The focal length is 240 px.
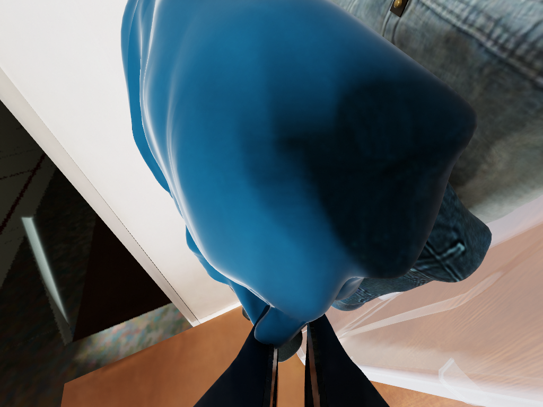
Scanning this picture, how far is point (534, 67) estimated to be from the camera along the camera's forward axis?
81mm

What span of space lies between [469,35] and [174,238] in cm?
60.9

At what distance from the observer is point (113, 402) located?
69.5 centimetres

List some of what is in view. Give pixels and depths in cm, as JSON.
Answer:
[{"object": "blue folded garment", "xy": [301, 175], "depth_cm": 3.3}]

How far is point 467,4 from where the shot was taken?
0.09 m

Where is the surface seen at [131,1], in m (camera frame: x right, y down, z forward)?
(-0.052, -0.074, 0.087)

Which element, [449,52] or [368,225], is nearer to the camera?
[368,225]

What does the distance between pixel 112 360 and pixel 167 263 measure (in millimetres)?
572

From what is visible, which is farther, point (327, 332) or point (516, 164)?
point (516, 164)

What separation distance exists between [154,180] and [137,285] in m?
0.40

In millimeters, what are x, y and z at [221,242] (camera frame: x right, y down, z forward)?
(-10, 8, 48)

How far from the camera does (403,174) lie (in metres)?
0.03

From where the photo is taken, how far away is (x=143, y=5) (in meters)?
0.08

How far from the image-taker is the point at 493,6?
0.281 ft

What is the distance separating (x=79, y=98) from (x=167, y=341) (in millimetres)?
781

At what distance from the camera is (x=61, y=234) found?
0.52 metres

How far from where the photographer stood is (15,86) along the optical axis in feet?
1.06

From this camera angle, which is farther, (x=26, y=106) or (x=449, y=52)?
(x=26, y=106)
